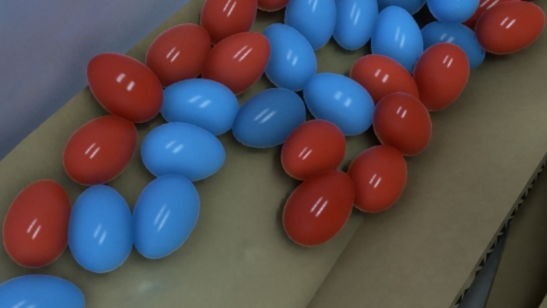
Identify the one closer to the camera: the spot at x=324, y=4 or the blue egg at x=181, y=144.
The blue egg at x=181, y=144
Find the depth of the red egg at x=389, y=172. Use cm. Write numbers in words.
Thirty centimetres
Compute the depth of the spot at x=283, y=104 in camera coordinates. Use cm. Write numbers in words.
Thirty-one centimetres
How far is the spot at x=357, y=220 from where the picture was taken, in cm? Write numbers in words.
Thirty-two centimetres
